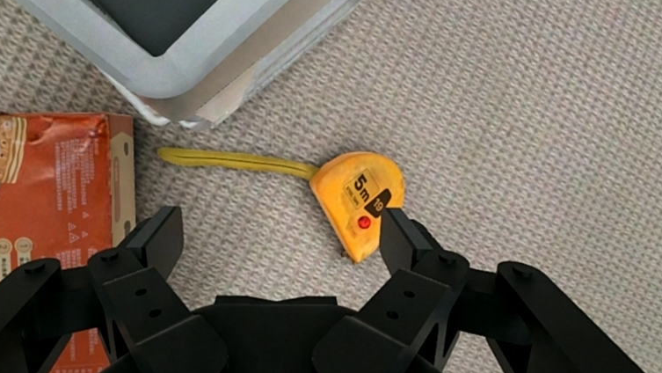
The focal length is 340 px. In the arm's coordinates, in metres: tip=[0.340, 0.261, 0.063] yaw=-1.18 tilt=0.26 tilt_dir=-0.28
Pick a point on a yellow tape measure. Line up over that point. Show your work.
Yellow tape measure: at (336, 186)
Going straight down, the gripper lands at: (258, 182)
Error right in the picture ~ 0.056 m
Error up in the picture ~ 0.001 m
Picture right, in the arm's axes = (cos(yaw), sin(yaw)) = (cos(-1.18), sin(-1.18)) = (0.381, -0.925)
Picture up, in the arm's axes = (-sin(yaw), cos(yaw)) = (0.925, 0.381)
Move = error right * picture right + error up * picture up = 0.056 * (0.381, -0.925) + 0.001 * (0.925, 0.381) = (0.022, -0.051) m
Goal = tip + move = (0.340, 0.261) + (0.022, -0.051) = (0.362, 0.210) m
Distance to move = sqrt(0.022**2 + (-0.051)**2) = 0.056 m
Lined up before the move (within 0.02 m)? 0.056 >= 0.02, so no
